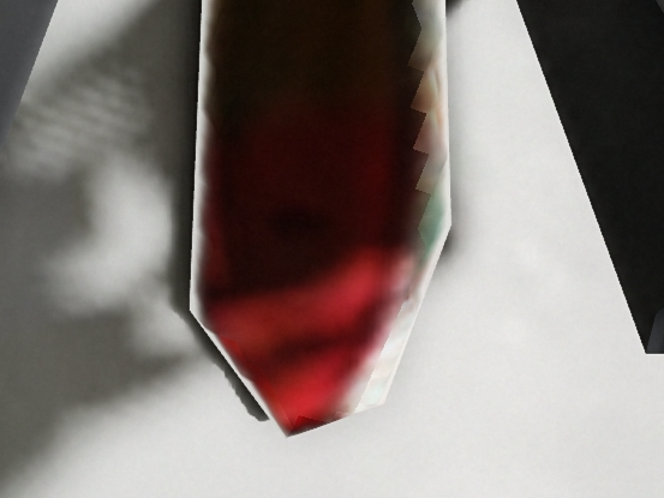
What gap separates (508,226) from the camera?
0.134 meters

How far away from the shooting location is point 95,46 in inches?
4.96

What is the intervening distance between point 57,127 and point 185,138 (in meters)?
0.015

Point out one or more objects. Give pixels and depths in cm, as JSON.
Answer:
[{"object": "red tipped paint brush", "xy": [311, 171], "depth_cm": 12.0}]

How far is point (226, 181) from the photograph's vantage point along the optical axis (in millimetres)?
120

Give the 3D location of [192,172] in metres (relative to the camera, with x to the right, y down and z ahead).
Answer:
(-0.017, -0.009, 0.131)

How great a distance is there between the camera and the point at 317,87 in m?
0.117

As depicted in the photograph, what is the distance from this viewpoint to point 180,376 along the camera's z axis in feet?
0.456

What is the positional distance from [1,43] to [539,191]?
7.1cm

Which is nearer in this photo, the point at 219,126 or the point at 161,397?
the point at 219,126

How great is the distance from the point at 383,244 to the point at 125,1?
4.0cm

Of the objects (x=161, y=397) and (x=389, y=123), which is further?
(x=161, y=397)

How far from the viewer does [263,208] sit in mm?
121

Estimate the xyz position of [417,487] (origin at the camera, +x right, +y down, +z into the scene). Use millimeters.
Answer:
(11, 31, 145)

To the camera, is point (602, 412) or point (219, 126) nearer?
point (219, 126)

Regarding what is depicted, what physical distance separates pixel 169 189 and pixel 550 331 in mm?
50

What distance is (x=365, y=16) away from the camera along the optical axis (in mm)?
115

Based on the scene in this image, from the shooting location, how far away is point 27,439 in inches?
5.56
